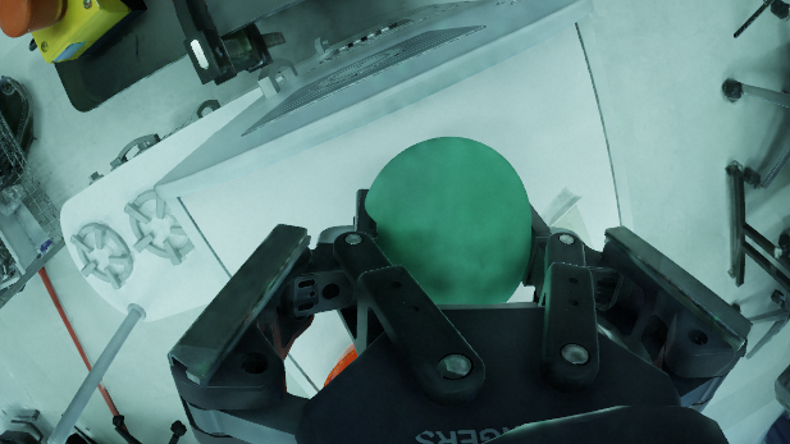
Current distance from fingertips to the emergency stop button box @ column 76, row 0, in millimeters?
From the end effector fingertips to the emergency stop button box @ column 76, row 0 it is 274 mm.
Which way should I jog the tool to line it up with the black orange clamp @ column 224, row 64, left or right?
The lateral correction needed for the black orange clamp @ column 224, row 64 is to the left.
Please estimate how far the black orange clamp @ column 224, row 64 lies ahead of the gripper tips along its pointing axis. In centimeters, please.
The remaining forward travel before the fingers are even with the black orange clamp @ column 224, row 64 is 12.5 cm.
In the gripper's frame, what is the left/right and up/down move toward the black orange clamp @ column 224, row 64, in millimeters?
Aligning the claw with the black orange clamp @ column 224, row 64 in the gripper frame takes 129 mm left and 45 mm up.
